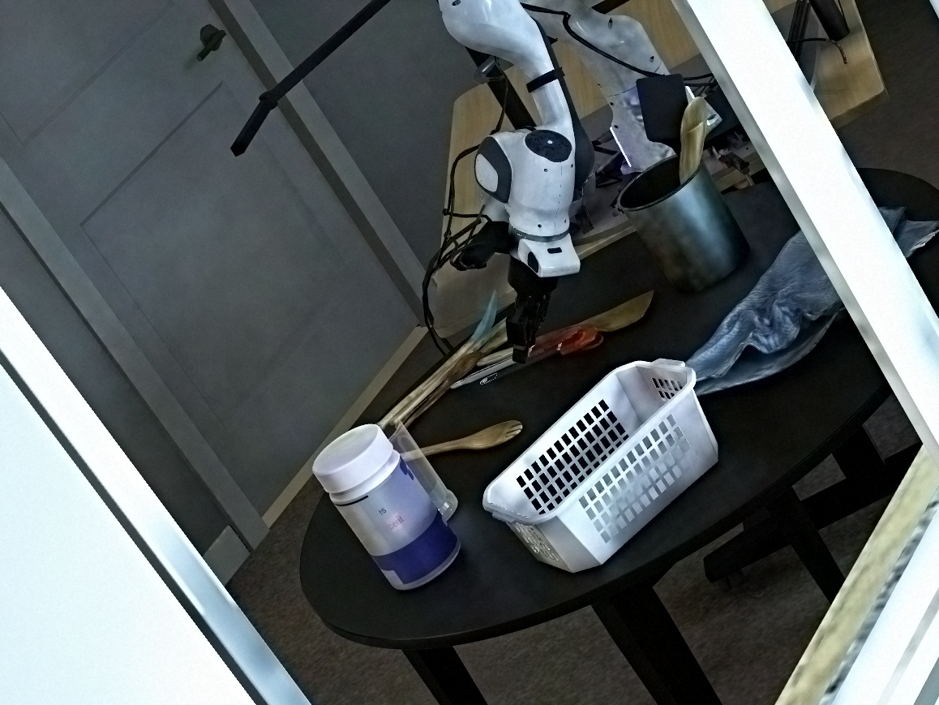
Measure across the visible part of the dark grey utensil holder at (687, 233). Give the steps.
True size ≈ 13.1 cm
Edges: (645, 244), (725, 202)
Apparent size = √((725 − 645)² + (244 − 202)²) = 90 px
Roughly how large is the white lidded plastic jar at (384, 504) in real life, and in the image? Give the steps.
True size ≈ 22.8 cm
Edges: (337, 438), (436, 576)
Apparent size = √((436 − 337)² + (576 − 438)²) = 170 px
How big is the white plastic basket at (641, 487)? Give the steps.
True size ≈ 29.2 cm
Edges: (522, 542), (693, 390)
Apparent size = √((693 − 522)² + (542 − 390)²) = 229 px
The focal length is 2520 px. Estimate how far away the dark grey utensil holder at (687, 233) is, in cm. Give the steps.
Distance = focal length × true size / apparent size = 2520 × 13.1 / 90 = 366.8 cm
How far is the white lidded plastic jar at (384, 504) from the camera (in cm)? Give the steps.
Distance = focal length × true size / apparent size = 2520 × 22.8 / 170 = 338.0 cm
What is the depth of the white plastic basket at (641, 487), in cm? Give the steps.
Distance = focal length × true size / apparent size = 2520 × 29.2 / 229 = 321.3 cm
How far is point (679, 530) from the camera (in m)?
3.115
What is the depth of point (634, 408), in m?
3.331
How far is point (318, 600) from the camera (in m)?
3.524
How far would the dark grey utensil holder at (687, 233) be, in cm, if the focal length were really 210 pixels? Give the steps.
Distance = focal length × true size / apparent size = 210 × 13.1 / 90 = 30.6 cm
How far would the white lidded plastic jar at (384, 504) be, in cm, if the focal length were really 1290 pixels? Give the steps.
Distance = focal length × true size / apparent size = 1290 × 22.8 / 170 = 173.0 cm
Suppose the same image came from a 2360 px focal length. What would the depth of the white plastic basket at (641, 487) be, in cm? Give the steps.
Distance = focal length × true size / apparent size = 2360 × 29.2 / 229 = 300.9 cm
